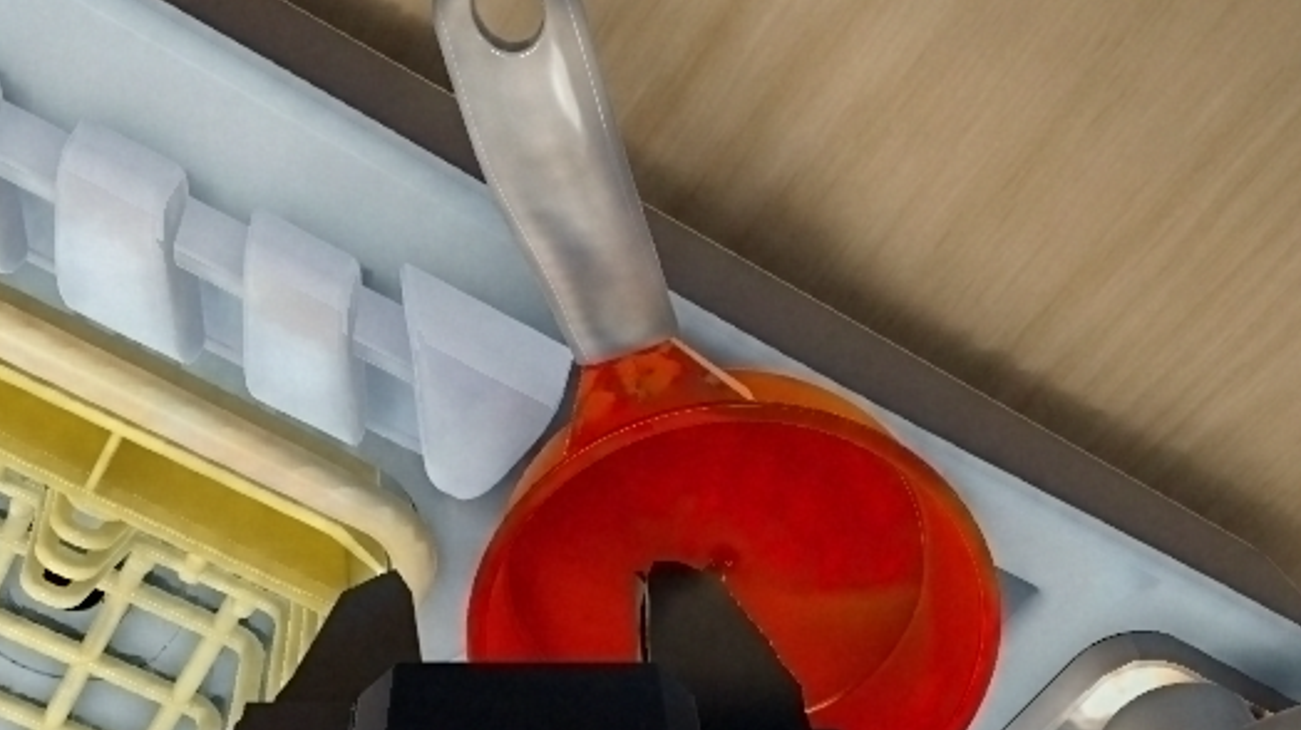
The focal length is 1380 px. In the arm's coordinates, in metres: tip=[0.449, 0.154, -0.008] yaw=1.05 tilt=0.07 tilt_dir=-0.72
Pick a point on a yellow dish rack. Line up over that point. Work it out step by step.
Yellow dish rack: pixel (95, 443)
Spot straight below the gripper: (520, 440)
Error right in the picture ~ -0.084 m
Error up in the picture ~ -0.019 m
Picture right, in the arm's axes = (cos(yaw), sin(yaw)) = (cos(1.05), sin(1.05)) = (0.498, 0.867)
Picture up, in the arm's axes = (-sin(yaw), cos(yaw)) = (-0.867, 0.498)
Move = error right * picture right + error up * picture up = -0.084 * (0.498, 0.867) + (-0.019) * (-0.867, 0.498) = (-0.025, -0.082) m
Goal = tip + move = (0.449, 0.154) + (-0.025, -0.082) = (0.424, 0.072) m
Length of the move = sqrt((-0.025)**2 + (-0.082)**2) = 0.086 m
Lined up to begin with (within 0.02 m)? 0.086 >= 0.02, so no
